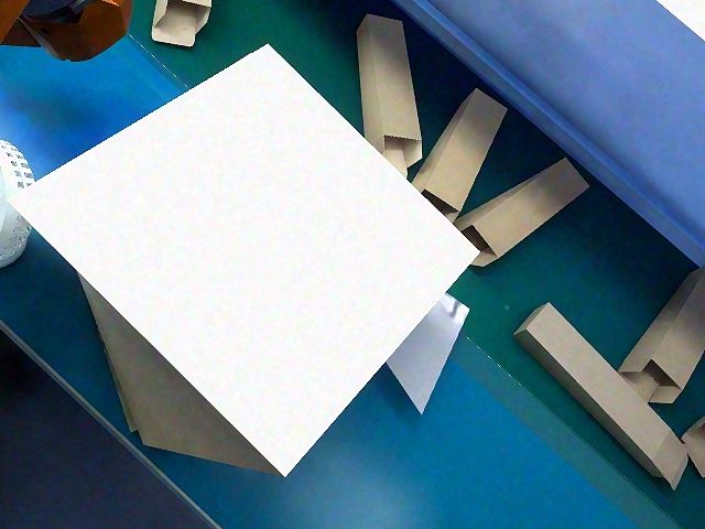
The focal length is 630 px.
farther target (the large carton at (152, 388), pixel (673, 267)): Pixel (673, 267)
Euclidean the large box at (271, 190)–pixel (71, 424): 106 centimeters
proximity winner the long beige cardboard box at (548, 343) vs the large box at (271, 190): The large box
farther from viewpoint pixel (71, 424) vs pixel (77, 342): Pixel (71, 424)
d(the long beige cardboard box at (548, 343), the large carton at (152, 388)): 57 centimeters
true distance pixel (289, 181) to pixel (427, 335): 31 centimeters
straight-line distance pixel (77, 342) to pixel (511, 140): 81 centimeters
